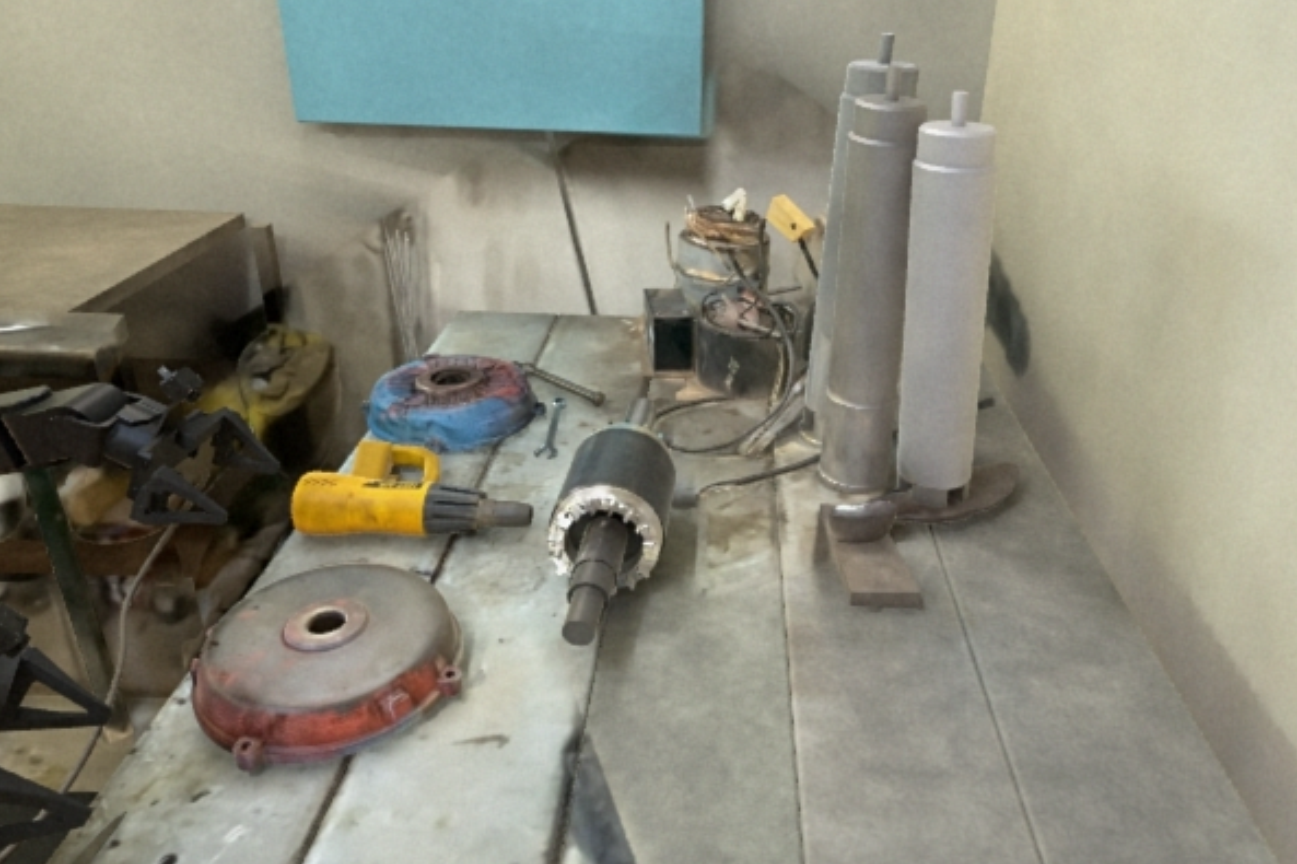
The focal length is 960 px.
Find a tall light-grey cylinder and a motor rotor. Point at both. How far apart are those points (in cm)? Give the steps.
Tall light-grey cylinder: pixel (950, 353), depth ≈ 107.7 cm
Motor rotor: pixel (631, 523), depth ≈ 101.7 cm
Difference in the image plane ≈ 39.7 cm
Depth difference = 107.7 - 101.7 = 6.0 cm
Total distance = √(difference in the image plane² + depth difference²) = √(39.7² + 6.0²) = 40.2 cm
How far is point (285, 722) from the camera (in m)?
0.791
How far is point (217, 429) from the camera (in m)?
1.058
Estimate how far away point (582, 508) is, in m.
0.983
